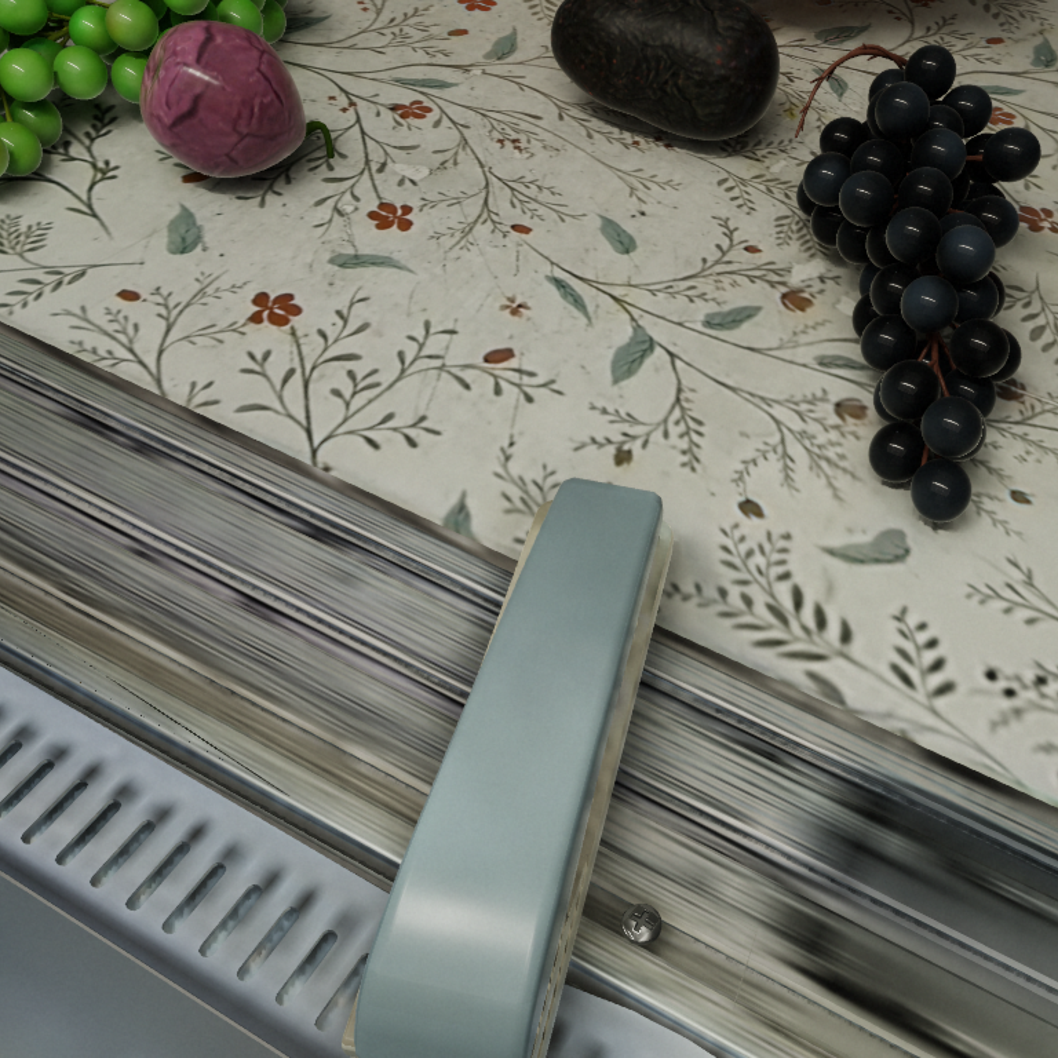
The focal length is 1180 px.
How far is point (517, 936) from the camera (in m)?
0.233
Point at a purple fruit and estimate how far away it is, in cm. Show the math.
Pixel: (236, 94)
Edge pixels: (140, 113), (294, 82)
Apparent span = √((294 − 140)² + (113 − 82)²) = 157 px
Real span ≈ 5.4 cm
Depth = focal length × real span ÷ apparent span = 1180 × 5.4 ÷ 157 = 40.6 cm
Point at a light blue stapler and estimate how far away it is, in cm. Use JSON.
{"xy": [486, 926], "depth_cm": 23.4}
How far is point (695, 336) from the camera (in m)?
0.410
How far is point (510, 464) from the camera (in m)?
0.365
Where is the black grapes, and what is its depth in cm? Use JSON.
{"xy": [871, 203], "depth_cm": 38.5}
